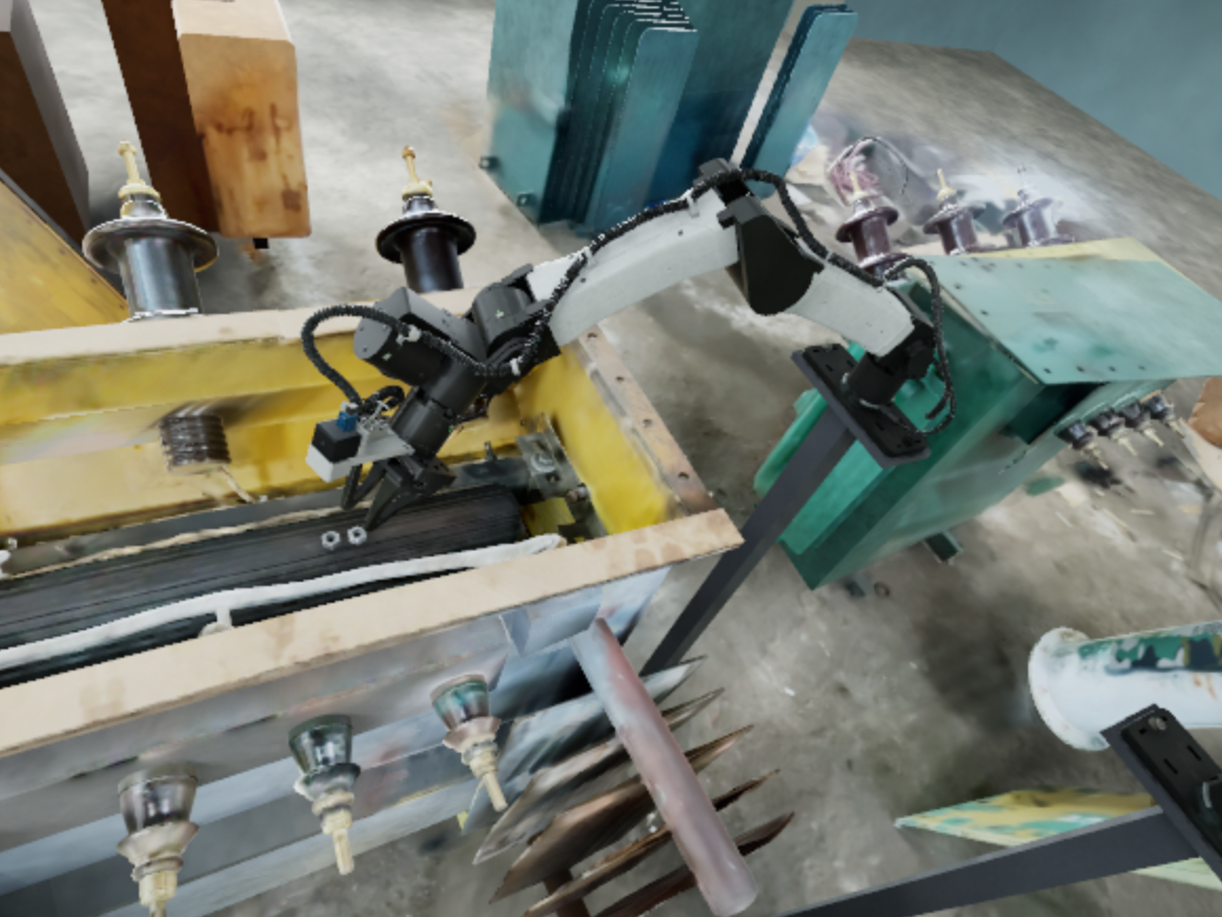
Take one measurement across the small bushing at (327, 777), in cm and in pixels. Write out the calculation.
True size ≈ 11.9 cm
Edges: (317, 716), (344, 874)
Size in pixels = √((344 - 317)² + (874 - 716)²) = 160 px
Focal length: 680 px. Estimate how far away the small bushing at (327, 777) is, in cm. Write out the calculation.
Depth = focal length × true size / size in pixels = 680 × 11.9 / 160 = 50.6 cm
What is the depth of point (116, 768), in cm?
48.1
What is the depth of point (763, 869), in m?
1.447
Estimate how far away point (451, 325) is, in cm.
61.4
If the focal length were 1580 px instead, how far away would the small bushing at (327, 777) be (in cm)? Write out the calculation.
Depth = focal length × true size / size in pixels = 1580 × 11.9 / 160 = 117.5 cm
